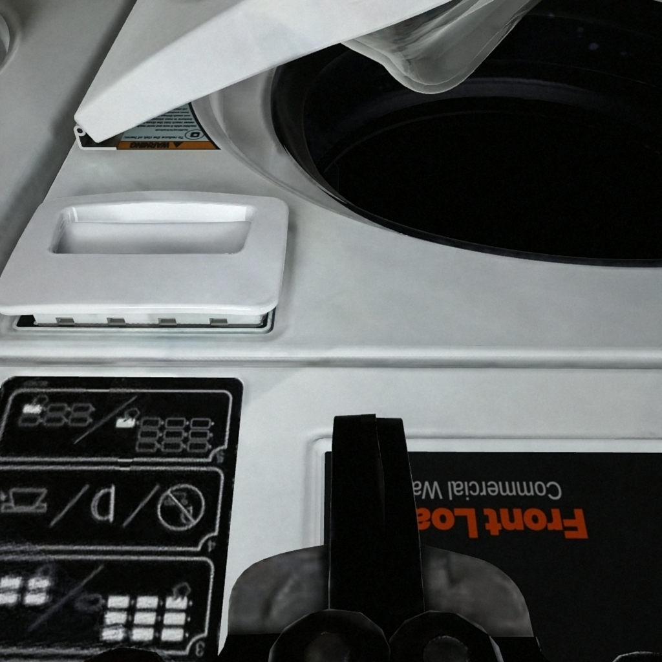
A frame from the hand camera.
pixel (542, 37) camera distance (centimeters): 73.8
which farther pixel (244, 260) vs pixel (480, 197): pixel (480, 197)
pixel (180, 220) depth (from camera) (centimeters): 38.4
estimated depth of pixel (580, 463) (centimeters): 29.0
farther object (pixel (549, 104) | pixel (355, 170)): pixel (355, 170)
